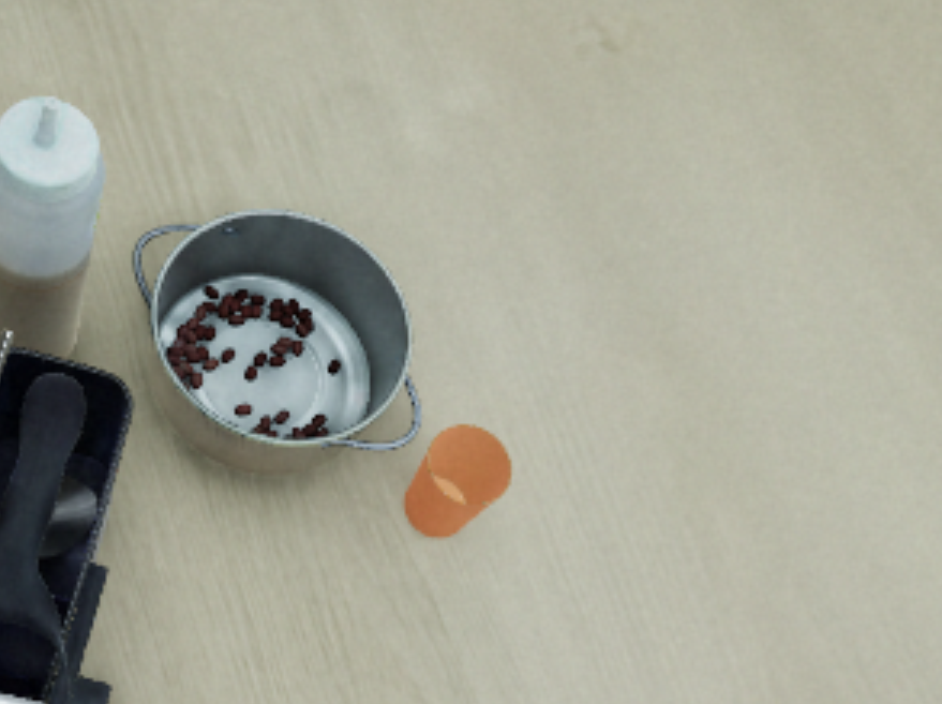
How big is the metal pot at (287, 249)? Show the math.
Real size ≈ 12.5 cm
Edge pixels: (259, 209), (298, 472)
Size in the image = sqrt((298 - 259)^2 + (472 - 209)^2) = 266 px
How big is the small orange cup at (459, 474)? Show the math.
Real size ≈ 5.9 cm
Edge pixels: (411, 523), (497, 437)
Size in the image = sqrt((497 - 411)^2 + (523 - 437)^2) = 122 px
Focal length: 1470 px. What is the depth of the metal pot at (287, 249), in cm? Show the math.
Distance = focal length * real size / size in the image = 1470 * 12.5 / 266 = 69.1 cm
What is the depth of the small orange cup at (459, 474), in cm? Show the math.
Distance = focal length * real size / size in the image = 1470 * 5.9 / 122 = 71.1 cm
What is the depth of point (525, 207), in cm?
79.4
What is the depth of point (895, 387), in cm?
80.5
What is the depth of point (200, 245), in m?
0.683
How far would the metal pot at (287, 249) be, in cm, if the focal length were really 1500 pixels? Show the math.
Distance = focal length * real size / size in the image = 1500 * 12.5 / 266 = 70.5 cm
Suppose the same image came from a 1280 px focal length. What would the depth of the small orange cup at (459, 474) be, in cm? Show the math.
Distance = focal length * real size / size in the image = 1280 * 5.9 / 122 = 61.9 cm
